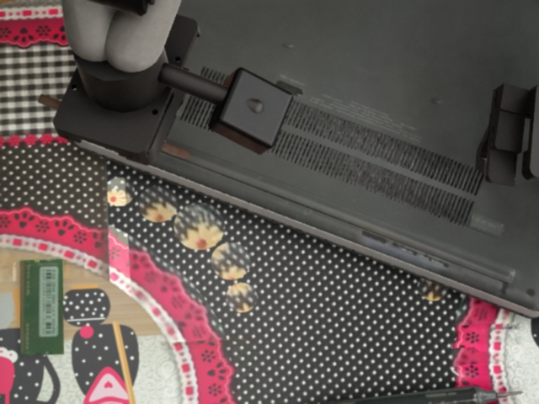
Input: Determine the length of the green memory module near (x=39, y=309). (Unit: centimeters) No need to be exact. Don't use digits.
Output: Seven centimetres
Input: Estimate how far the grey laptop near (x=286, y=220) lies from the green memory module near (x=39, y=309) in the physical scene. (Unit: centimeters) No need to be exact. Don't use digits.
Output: Eighteen centimetres
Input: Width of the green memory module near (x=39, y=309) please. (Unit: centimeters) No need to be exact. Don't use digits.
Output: Three centimetres
